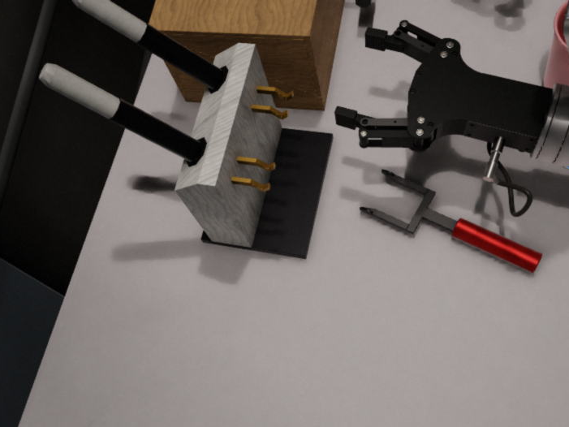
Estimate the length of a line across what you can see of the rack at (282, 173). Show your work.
Actual span ≈ 14.7 cm
Opposite edges: (235, 247), (271, 87)
Apparent span = √((271 - 235)² + (247 - 87)²) = 164 px
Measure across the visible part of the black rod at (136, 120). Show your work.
Actual span ≈ 12.5 cm
Opposite edges: (41, 70), (199, 154)
Apparent span = √((199 - 41)² + (154 - 70)²) = 179 px
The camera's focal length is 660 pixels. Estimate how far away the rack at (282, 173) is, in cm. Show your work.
Depth = focal length × actual span / apparent span = 660 × 14.7 / 164 = 59.2 cm
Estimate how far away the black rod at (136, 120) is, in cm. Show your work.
Depth = focal length × actual span / apparent span = 660 × 12.5 / 179 = 46.1 cm
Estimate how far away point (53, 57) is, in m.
1.124
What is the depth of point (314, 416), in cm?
54.0
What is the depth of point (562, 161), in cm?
48.2
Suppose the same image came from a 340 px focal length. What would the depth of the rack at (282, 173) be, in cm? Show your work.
Depth = focal length × actual span / apparent span = 340 × 14.7 / 164 = 30.5 cm
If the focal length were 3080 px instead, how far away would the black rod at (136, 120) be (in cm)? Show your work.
Depth = focal length × actual span / apparent span = 3080 × 12.5 / 179 = 215.1 cm
